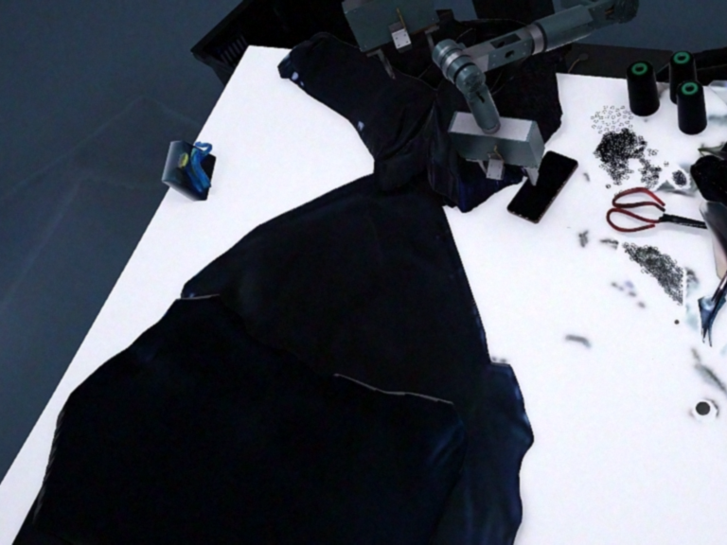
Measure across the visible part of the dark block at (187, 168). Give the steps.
Actual size ≈ 10.4 cm
Edge pixels: (165, 163), (212, 175)
Size in pixels = √((212 − 165)² + (175 − 163)²) = 49 px
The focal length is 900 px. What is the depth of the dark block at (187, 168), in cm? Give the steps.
Distance = focal length × actual size / size in pixels = 900 × 10.4 / 49 = 191.0 cm
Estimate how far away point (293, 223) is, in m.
1.84
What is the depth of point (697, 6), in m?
2.94
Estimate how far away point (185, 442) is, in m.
1.58
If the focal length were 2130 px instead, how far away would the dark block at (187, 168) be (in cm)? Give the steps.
Distance = focal length × actual size / size in pixels = 2130 × 10.4 / 49 = 452.1 cm
